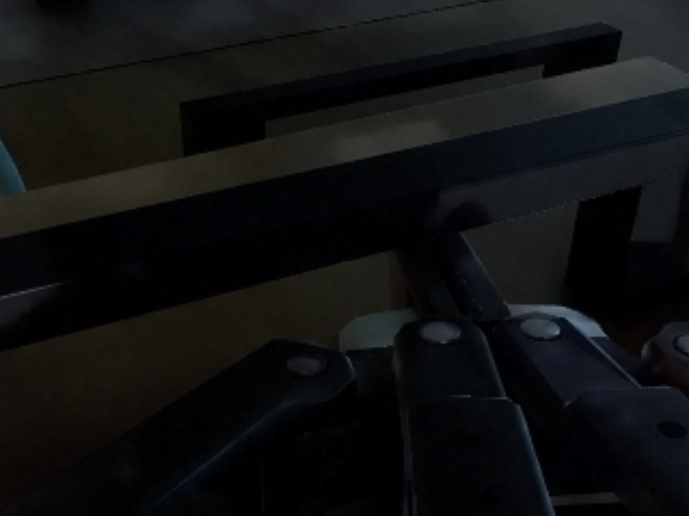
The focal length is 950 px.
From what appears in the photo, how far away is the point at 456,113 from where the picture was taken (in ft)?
0.878

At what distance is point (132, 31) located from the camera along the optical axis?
0.575 meters

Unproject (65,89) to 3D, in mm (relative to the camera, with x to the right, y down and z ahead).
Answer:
(-151, -91, 498)

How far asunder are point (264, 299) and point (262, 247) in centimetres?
5.4

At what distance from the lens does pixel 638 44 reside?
567mm

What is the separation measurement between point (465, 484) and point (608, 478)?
1.8cm

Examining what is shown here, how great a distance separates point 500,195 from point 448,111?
117 mm

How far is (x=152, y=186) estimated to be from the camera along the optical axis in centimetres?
22.9

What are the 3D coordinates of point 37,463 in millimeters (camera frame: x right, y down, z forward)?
(-50, 33, 152)

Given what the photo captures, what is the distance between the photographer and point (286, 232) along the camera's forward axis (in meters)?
0.139

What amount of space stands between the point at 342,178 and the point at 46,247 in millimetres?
48

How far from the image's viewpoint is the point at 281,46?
1.826 ft

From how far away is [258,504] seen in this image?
0.125 m

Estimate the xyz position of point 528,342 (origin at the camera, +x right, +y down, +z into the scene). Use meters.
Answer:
(0.023, 0.010, 0.121)

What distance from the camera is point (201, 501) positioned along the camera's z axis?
0.097m

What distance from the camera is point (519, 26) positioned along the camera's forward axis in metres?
0.589
